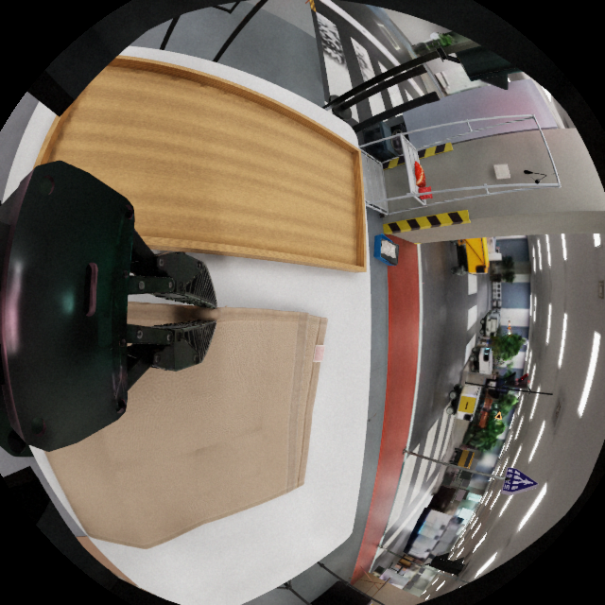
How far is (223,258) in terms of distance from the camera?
274 millimetres

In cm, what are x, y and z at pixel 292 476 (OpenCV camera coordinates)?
(-1.7, 30.7, 34.3)

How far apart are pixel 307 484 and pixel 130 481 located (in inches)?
13.29

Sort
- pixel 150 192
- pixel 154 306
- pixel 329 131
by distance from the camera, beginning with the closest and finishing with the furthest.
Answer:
pixel 154 306 → pixel 150 192 → pixel 329 131

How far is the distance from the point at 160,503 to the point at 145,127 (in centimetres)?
45.0

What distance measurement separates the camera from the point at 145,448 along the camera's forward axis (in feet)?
0.57

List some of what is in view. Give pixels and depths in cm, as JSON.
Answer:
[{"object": "rack", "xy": [373, 189], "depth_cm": 180.5}, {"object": "wooden tray wall", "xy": [162, 242], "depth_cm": 20.4}]

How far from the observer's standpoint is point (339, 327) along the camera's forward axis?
16.25 inches

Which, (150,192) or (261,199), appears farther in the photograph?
(261,199)

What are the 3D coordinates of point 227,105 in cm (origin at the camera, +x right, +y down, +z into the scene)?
(-10.7, -28.0, 24.7)

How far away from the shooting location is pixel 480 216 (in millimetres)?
1362

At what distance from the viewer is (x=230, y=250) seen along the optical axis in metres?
0.25

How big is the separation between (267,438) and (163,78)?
0.53m

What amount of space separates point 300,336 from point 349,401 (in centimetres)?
20.8

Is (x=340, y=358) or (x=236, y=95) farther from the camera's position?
(x=340, y=358)

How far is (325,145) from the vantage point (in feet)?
1.22

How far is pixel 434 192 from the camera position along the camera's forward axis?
1.32 meters

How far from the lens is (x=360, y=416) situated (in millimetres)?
471
